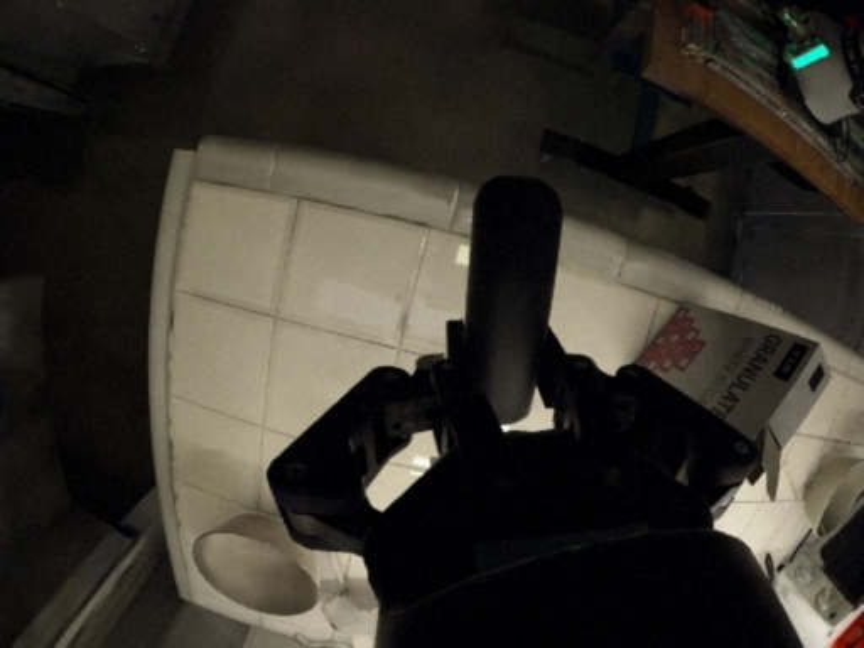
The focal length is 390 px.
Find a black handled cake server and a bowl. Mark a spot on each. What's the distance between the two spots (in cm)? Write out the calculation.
Black handled cake server: pixel (523, 247), depth: about 12.2 cm
Bowl: pixel (233, 559), depth: about 35.9 cm
Difference across the image: about 39.8 cm
Depth difference = 35.9 - 12.2 = 23.7 cm
Distance = sqrt(difference across the image^2 + depth difference^2) = sqrt(39.8^2 + 23.7^2) = 46.3 cm
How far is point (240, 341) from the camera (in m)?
0.325
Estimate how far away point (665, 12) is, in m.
0.374
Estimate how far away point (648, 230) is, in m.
1.209
